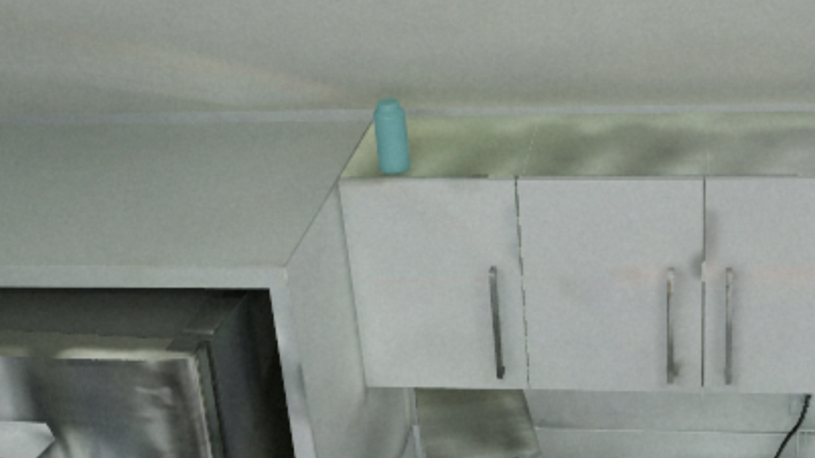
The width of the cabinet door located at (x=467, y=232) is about 1 foot.
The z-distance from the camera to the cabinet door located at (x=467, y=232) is 8 feet.
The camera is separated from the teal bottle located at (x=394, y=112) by 8 feet.
